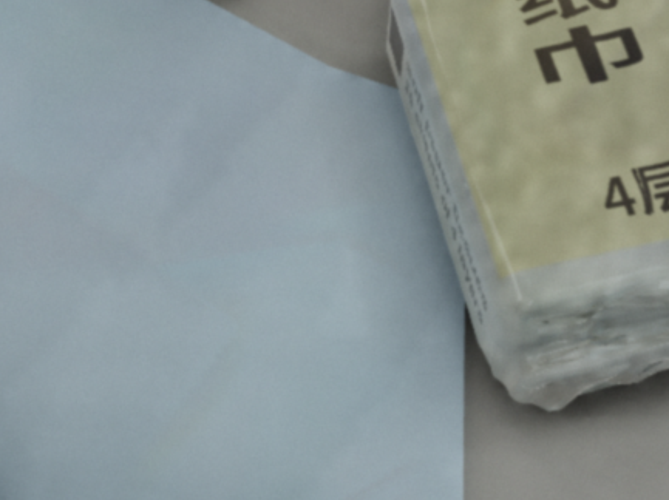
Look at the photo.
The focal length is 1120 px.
Q: What's the depth to the spot at column 349, row 196?
A: 0.221 metres
Q: What's the depth to the spot at column 379, row 178?
A: 0.222 metres
Q: What's the depth to the spot at column 410, row 337?
A: 0.207 metres
